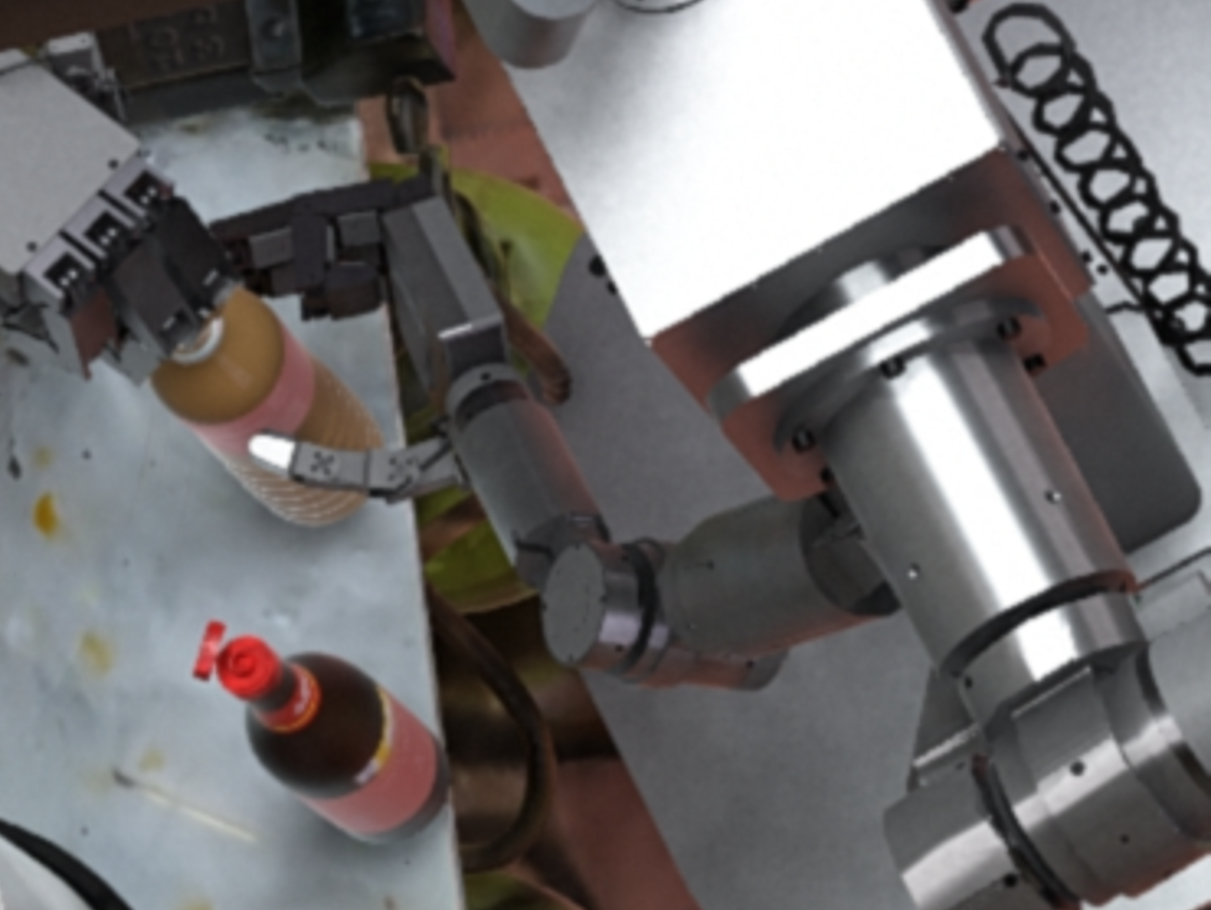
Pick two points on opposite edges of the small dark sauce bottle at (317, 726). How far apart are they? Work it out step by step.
Physical size ≈ 7.0 cm
Endpoints: (276, 778), (362, 671)
Size in the image = sqrt((362 - 276)^2 + (778 - 671)^2) = 137 px
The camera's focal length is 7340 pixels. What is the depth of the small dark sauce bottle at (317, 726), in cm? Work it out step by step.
Depth = focal length * physical size / size in the image = 7340 * 7.0 / 137 = 375.0 cm
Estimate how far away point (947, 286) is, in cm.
309.4
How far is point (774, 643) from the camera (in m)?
3.487
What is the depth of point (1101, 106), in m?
3.548
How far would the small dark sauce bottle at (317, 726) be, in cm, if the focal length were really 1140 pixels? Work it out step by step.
Depth = focal length * physical size / size in the image = 1140 * 7.0 / 137 = 58.2 cm
